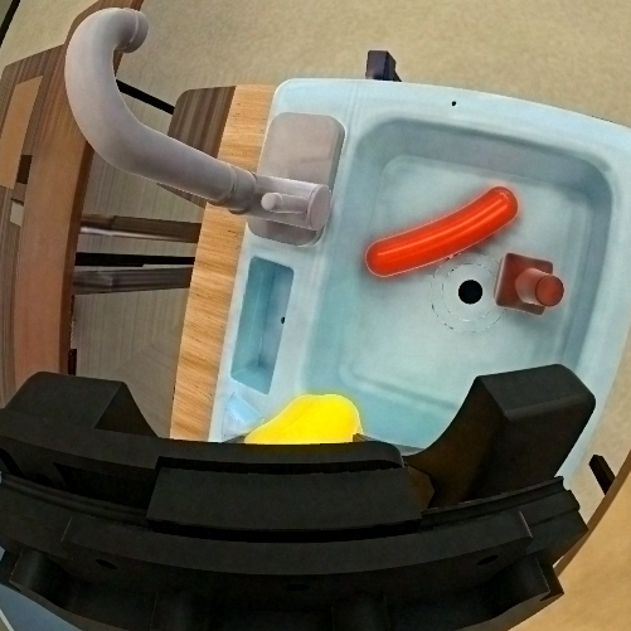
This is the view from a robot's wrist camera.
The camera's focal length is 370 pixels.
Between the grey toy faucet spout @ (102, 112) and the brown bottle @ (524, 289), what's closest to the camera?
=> the grey toy faucet spout
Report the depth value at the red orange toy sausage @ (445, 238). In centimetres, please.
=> around 23 centimetres
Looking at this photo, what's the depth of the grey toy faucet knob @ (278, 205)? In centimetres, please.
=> around 15 centimetres
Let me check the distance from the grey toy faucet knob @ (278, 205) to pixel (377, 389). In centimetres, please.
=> around 18 centimetres
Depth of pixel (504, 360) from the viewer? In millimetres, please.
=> around 251 millimetres
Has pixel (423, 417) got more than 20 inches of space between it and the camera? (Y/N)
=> N
